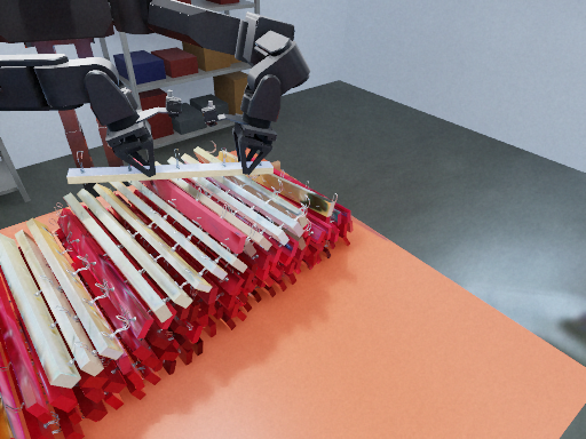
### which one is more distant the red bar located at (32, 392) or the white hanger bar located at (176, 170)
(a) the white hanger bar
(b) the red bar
(a) the white hanger bar

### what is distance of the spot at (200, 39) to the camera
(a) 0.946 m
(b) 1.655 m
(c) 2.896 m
(a) 0.946 m

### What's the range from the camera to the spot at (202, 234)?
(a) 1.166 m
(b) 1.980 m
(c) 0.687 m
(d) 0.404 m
(c) 0.687 m

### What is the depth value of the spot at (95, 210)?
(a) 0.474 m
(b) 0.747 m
(b) 0.747 m

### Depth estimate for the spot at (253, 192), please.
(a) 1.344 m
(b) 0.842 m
(b) 0.842 m

